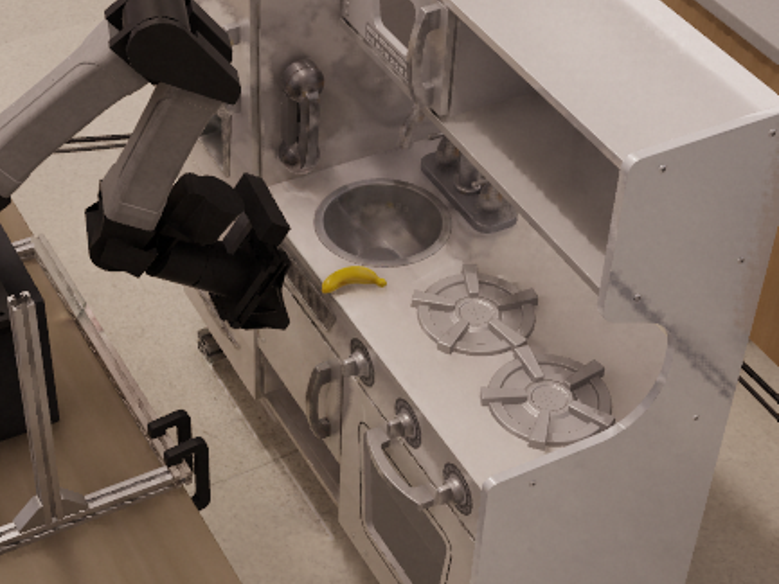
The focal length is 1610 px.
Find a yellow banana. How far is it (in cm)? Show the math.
Pixel: (355, 277)
Edge pixels: (324, 281), (377, 275)
Size in pixels = √((377 − 324)² + (281 − 275)²) = 53 px
Real size ≈ 6.0 cm
Depth = focal length × real size / size in pixels = 1610 × 6.0 / 53 = 182.3 cm
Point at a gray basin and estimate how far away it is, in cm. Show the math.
Pixel: (393, 211)
Edge pixels: (313, 222), (451, 222)
Size in pixels = 451 − 313 = 138 px
Real size ≈ 15.9 cm
Depth = focal length × real size / size in pixels = 1610 × 15.9 / 138 = 185.5 cm
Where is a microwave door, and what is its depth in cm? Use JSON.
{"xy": [423, 40], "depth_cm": 161.0}
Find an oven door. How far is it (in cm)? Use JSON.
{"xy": [432, 545], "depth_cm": 175.1}
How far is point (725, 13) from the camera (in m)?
2.20
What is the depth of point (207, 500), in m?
1.77
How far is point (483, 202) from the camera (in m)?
1.85
